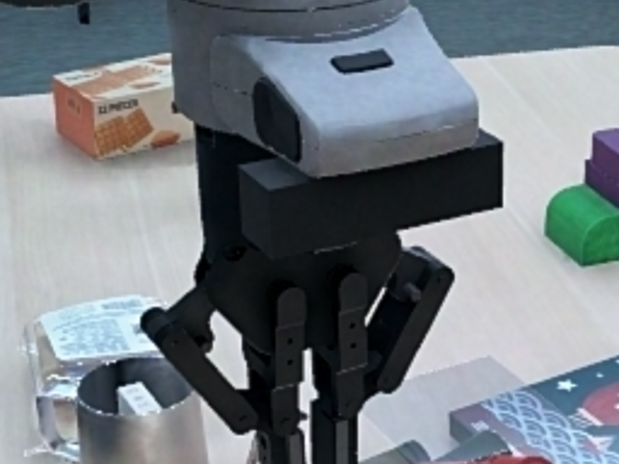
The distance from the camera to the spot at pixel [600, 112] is 142.5 cm.
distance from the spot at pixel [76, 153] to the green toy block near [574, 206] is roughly 45.1 cm
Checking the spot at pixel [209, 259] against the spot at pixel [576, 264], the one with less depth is the spot at pixel [209, 259].
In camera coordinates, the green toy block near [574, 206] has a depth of 114.8 cm.
